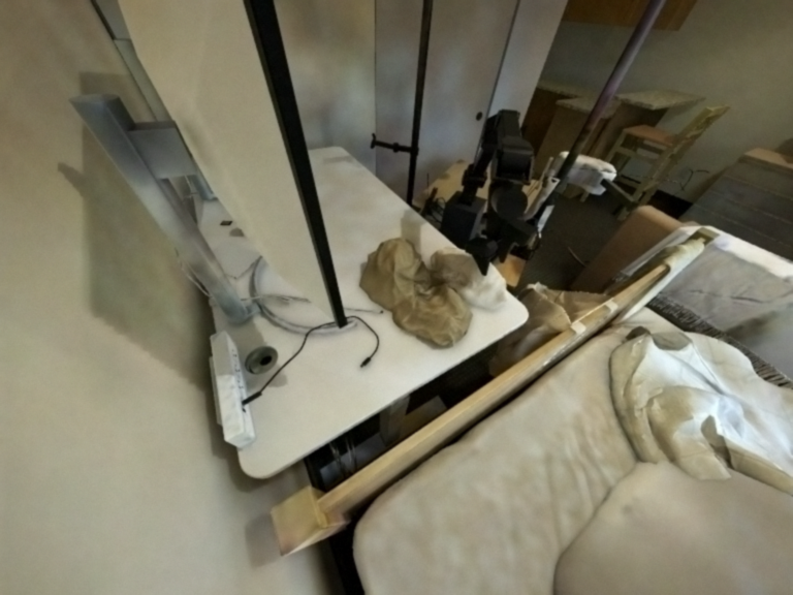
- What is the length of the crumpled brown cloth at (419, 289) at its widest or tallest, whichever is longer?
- 34.2 cm
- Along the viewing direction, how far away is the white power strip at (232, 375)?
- 45.7 cm
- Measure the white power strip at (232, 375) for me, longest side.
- 22.3 cm
